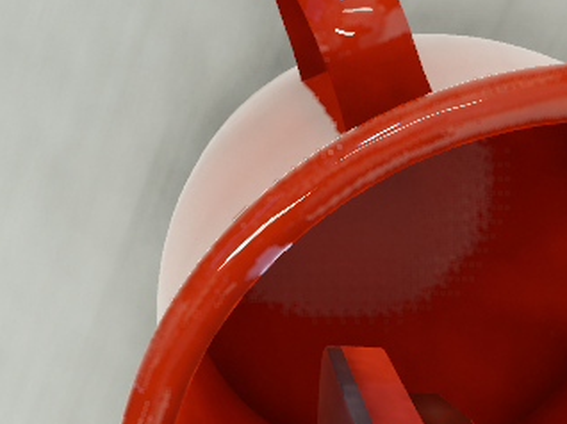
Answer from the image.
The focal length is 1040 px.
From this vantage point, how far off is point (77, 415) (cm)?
18.7 centimetres

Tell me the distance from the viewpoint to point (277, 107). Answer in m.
0.141 metres

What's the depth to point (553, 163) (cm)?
17.9 centimetres

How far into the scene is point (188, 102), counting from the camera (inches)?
6.8 inches

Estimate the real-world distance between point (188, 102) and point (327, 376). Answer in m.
0.072 metres

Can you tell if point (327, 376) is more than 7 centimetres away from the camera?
yes

